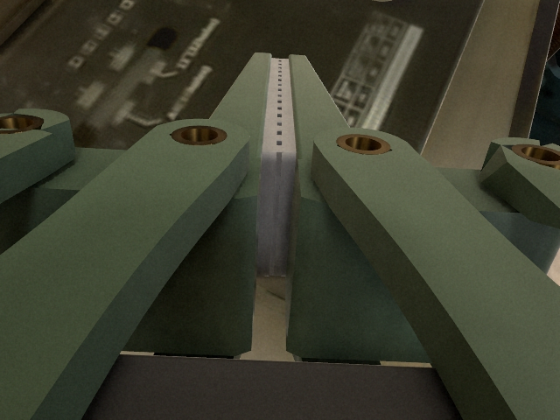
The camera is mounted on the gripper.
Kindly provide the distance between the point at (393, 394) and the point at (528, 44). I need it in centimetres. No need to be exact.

about 23 cm

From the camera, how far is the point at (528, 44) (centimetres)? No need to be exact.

about 20 cm

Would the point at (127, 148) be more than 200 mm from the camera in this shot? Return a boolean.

false

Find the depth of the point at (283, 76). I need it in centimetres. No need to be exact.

about 10 cm

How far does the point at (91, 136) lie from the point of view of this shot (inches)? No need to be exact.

about 5 in

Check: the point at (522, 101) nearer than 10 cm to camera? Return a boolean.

false

